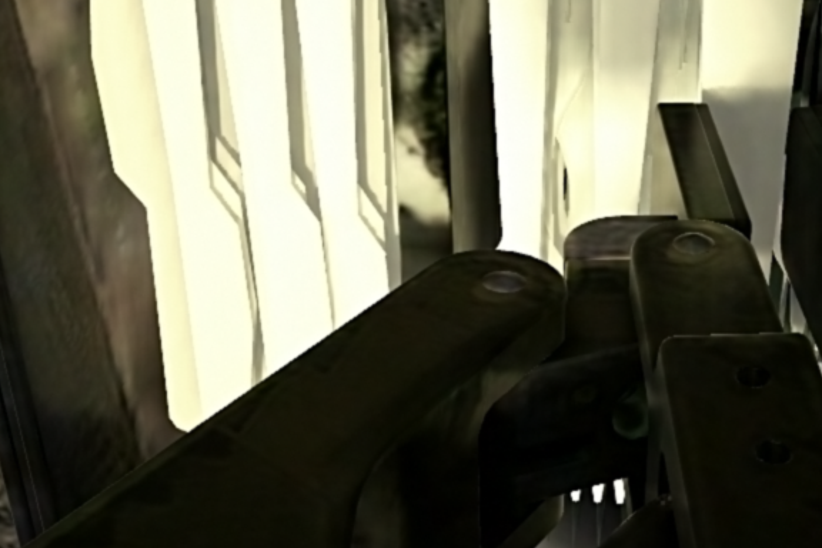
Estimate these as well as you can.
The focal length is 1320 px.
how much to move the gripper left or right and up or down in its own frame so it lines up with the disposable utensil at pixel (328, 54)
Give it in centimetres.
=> 7.0 cm to the left; 2.8 cm down.
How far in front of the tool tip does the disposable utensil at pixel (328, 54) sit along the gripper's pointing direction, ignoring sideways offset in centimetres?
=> About 12.9 cm.
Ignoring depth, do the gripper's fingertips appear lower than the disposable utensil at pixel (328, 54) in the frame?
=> Yes.
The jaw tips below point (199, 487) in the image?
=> No.
